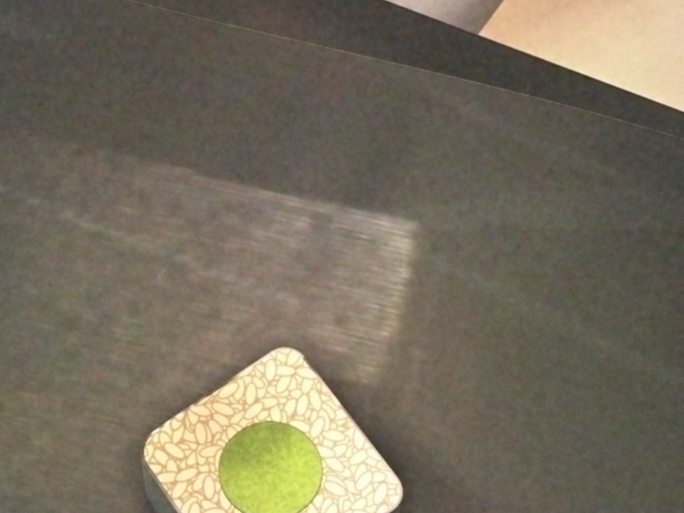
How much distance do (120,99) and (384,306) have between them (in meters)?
0.070

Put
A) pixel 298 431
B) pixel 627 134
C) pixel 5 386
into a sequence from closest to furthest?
pixel 298 431 → pixel 5 386 → pixel 627 134

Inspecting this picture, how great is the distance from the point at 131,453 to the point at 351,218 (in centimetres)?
6.5

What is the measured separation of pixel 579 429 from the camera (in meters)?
0.396

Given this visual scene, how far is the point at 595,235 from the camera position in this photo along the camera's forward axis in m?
0.412

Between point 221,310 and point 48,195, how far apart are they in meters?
0.043

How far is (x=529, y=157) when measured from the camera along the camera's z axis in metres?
0.418

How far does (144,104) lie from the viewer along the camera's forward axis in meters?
0.420

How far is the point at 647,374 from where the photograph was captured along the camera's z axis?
401mm

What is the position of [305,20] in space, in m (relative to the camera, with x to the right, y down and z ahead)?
(-0.008, -0.050, 0.431)

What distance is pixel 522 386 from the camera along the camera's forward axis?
1.308 ft

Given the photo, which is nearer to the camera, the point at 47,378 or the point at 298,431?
the point at 298,431

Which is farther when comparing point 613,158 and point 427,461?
point 613,158

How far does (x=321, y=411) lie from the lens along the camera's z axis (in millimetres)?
372

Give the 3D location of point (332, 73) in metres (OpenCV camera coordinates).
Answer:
(-0.002, -0.038, 0.424)

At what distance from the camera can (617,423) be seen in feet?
1.300

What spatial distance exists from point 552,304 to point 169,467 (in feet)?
0.286
